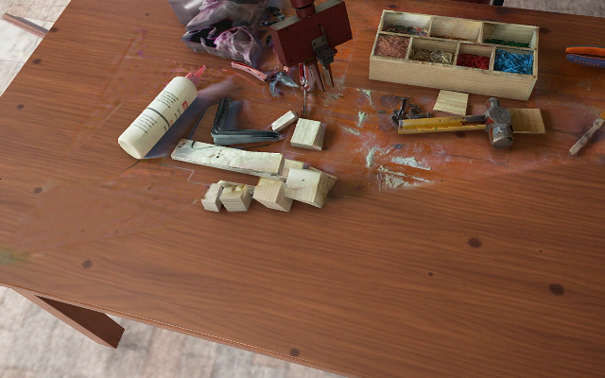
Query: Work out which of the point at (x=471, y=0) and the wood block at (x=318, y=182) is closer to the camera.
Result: wood block at (x=318, y=182)
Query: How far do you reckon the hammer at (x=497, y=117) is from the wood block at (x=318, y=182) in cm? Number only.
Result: 35.5
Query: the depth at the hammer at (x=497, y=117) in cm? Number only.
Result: 94.8
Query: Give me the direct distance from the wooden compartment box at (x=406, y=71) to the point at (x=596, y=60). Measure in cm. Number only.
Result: 37.2
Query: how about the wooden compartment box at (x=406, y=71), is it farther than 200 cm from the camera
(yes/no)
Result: No.
